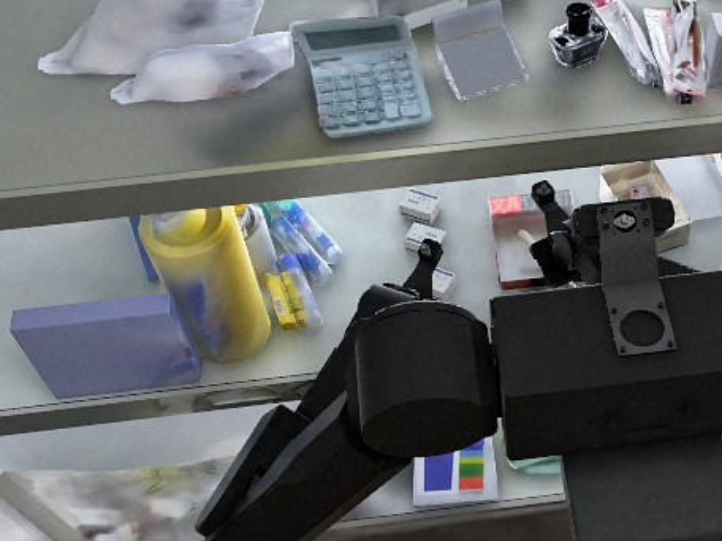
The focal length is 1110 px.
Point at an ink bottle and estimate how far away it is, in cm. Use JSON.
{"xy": [577, 46], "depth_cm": 125.7}
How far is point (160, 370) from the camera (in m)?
1.512
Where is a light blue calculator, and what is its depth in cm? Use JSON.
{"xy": [363, 78], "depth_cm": 125.1}
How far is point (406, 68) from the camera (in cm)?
125.8
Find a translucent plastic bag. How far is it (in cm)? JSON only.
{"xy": [154, 78], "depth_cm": 124.4}
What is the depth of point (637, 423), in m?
1.017
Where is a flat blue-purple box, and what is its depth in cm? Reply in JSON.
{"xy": [87, 344], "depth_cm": 144.1}
